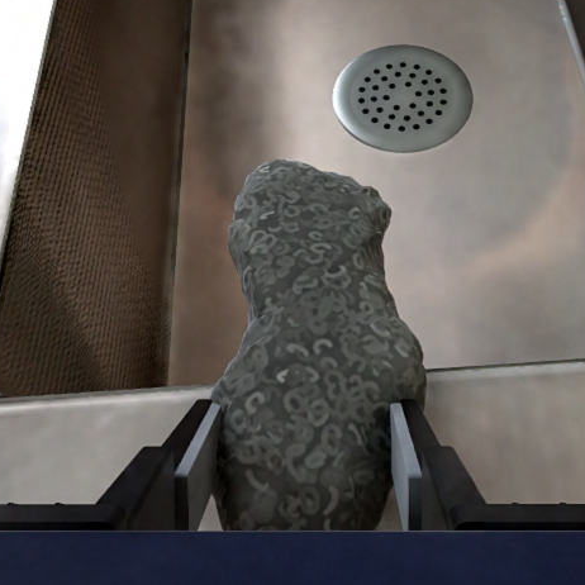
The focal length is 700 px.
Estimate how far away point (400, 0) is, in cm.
62.7
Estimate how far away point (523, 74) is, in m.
0.58
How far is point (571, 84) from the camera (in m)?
0.57
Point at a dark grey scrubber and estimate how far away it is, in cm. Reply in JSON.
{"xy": [293, 412], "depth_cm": 18.9}
